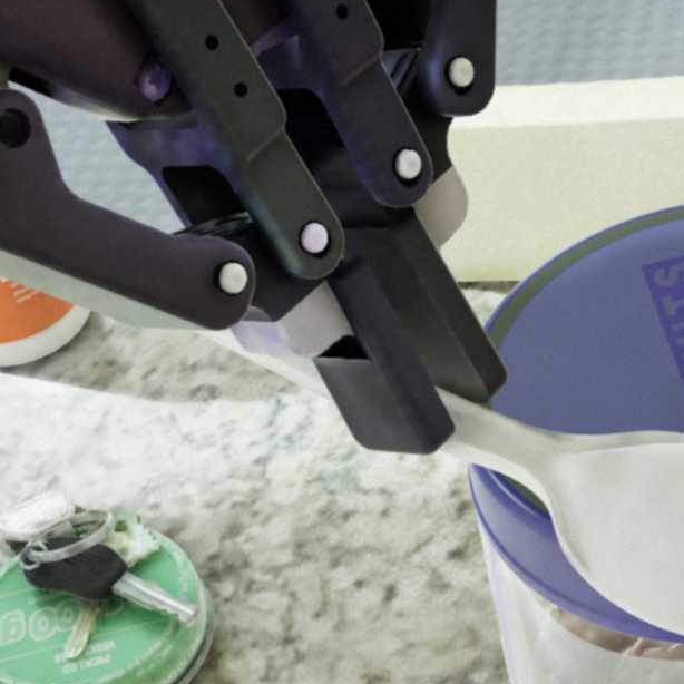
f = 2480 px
Give the depth of the keys seen at <88, 577> relative to the camera. Give it in inches. Roughly is fine. Return JSON.
Answer: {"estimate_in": 29}
Estimate depth: the surface at <183, 367>. Give it in inches. Roughly is fine. Return JSON.
Answer: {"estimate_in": 33}
How far is it from the keys seen at <88, 577> over to the surface at <603, 470> (inches)? Roughly is fine. Return JSON.
Answer: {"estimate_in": 14}
Compare the surface at <539, 489> with the surface at <626, 414>: which one is closer to the camera? Return JSON.
Answer: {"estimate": "surface at <539, 489>"}
What depth does the camera see the surface at <474, 196> at (inches)? Roughly is fine. Return JSON.
Answer: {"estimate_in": 32}
